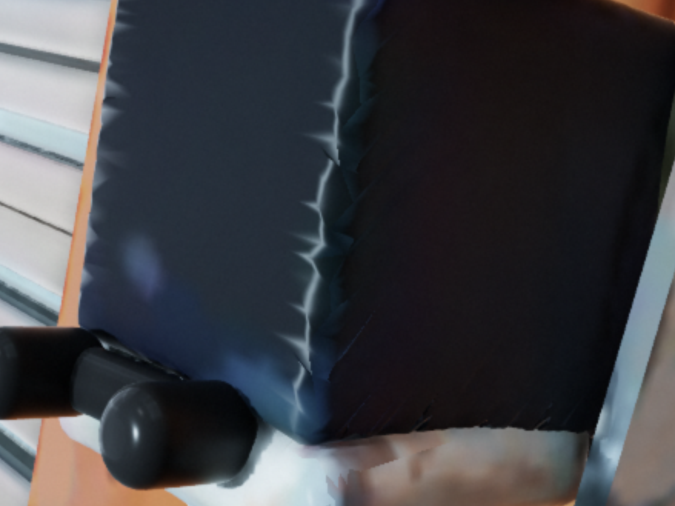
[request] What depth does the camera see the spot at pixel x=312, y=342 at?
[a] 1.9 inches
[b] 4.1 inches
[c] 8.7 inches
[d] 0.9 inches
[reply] [b]
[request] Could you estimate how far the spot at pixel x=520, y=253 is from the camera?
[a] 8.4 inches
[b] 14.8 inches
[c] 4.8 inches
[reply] [c]
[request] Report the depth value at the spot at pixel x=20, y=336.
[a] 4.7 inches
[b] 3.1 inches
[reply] [a]
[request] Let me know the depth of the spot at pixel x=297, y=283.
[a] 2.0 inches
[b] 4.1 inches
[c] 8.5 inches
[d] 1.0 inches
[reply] [b]
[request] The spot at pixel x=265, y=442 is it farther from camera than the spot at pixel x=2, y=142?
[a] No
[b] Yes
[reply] [a]
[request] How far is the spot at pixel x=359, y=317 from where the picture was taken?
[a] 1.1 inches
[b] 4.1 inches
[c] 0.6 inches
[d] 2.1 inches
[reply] [b]
